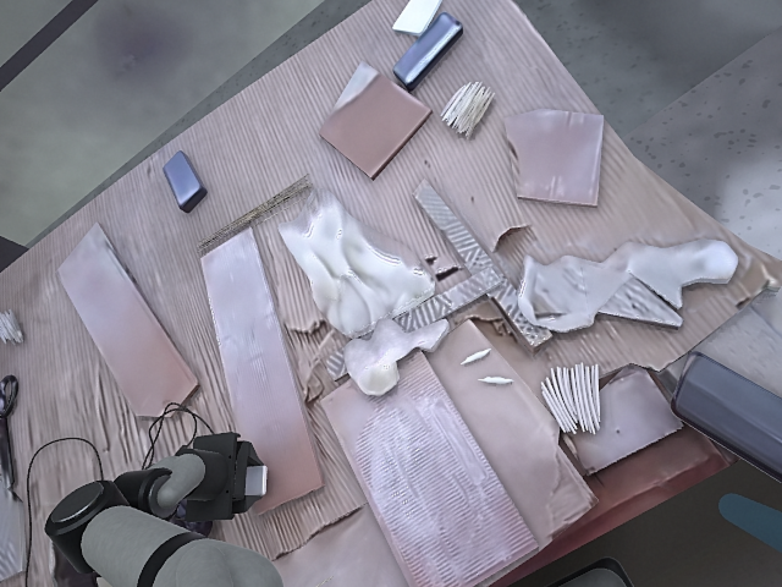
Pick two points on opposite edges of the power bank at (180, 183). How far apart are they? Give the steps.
True size ≈ 5.9 cm
Endpoints: (171, 189), (197, 174)
Apparent size = √((197 − 171)² + (189 − 174)²) = 30 px
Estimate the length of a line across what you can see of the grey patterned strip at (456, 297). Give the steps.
True size ≈ 15.5 cm
Endpoints: (400, 328), (497, 275)
Apparent size = √((497 − 400)² + (328 − 275)²) = 111 px
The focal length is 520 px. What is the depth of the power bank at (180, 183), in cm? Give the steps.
Distance = focal length × true size / apparent size = 520 × 5.9 / 30 = 102.3 cm
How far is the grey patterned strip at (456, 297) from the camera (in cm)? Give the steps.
Distance = focal length × true size / apparent size = 520 × 15.5 / 111 = 72.6 cm
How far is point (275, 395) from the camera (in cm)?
78.0
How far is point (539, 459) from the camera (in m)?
0.645
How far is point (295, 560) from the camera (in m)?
0.705
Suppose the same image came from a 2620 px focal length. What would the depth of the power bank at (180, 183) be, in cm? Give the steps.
Distance = focal length × true size / apparent size = 2620 × 5.9 / 30 = 515.3 cm
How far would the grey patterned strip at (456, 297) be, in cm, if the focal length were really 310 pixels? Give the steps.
Distance = focal length × true size / apparent size = 310 × 15.5 / 111 = 43.3 cm
